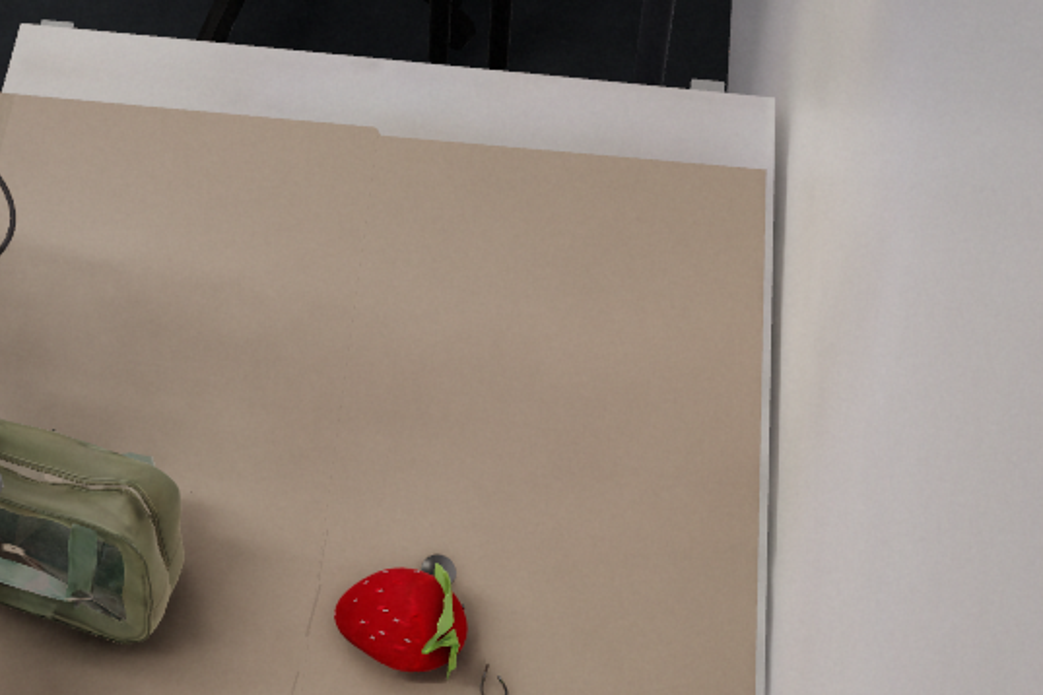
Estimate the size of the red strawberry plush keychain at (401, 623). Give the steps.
Physical size ≈ 10.5 cm
Edges: (344, 636), (463, 611)
Size in the image = √((463 - 344)² + (636 - 611)²) = 122 px
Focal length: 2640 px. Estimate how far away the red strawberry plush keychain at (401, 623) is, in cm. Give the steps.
Distance = focal length × physical size / size in the image = 2640 × 10.5 / 122 = 227.2 cm
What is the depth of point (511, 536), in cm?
234.9
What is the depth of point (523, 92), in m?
2.66
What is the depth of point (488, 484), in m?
2.38
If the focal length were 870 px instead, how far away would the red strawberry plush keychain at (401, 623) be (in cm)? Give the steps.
Distance = focal length × physical size / size in the image = 870 × 10.5 / 122 = 74.9 cm
